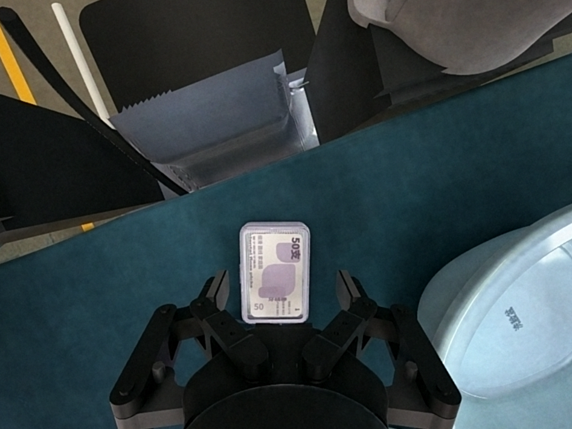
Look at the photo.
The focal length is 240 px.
Input: How much distance separates the camera from the clear box near x=276, y=286?
Output: Looks like 202 mm.
Input: Find the distance between the point at x=276, y=263 and the camera.
Output: The camera is 199 mm from the point at x=276, y=263.
Input: For the point at x=107, y=164 and the point at x=119, y=280, whose distance to the camera is larger?
Output: That's the point at x=107, y=164.
Input: depth of the point at x=461, y=229
Output: It's about 230 mm away.
Input: Of the point at x=516, y=187 and the point at x=340, y=413, which is a longer way from the camera?
Output: The point at x=516, y=187 is farther.
